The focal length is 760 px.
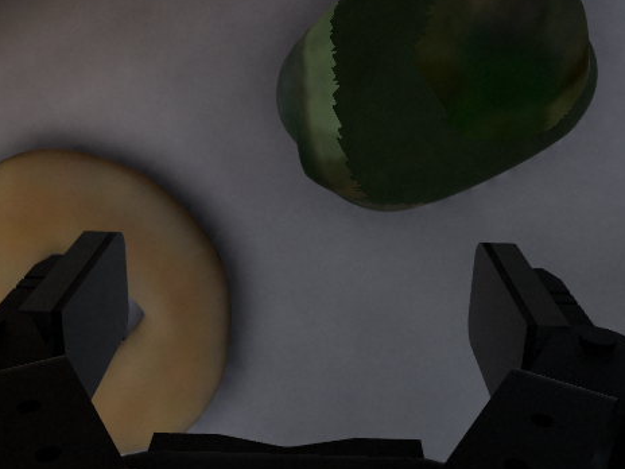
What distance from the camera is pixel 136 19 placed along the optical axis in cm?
22.7

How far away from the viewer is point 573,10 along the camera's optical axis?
0.170 m

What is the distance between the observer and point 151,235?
0.236 meters

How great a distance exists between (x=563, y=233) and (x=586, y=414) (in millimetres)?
170

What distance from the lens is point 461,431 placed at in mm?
274

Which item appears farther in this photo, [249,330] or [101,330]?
[249,330]

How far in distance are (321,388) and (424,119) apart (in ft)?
0.417

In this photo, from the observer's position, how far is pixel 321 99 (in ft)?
0.608

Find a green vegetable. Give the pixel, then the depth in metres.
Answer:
(380, 62), 0.176 metres

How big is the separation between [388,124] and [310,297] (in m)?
0.094

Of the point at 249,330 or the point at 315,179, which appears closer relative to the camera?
the point at 315,179

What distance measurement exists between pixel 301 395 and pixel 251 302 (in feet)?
0.132

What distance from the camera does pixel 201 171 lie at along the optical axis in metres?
0.244

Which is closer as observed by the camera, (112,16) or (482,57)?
(482,57)

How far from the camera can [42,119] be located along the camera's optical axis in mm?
241

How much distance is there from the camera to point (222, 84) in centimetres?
23.3

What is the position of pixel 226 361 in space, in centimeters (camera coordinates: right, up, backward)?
(-2.9, -4.4, -26.1)

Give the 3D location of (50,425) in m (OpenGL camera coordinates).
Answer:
(-0.027, -0.019, -0.078)
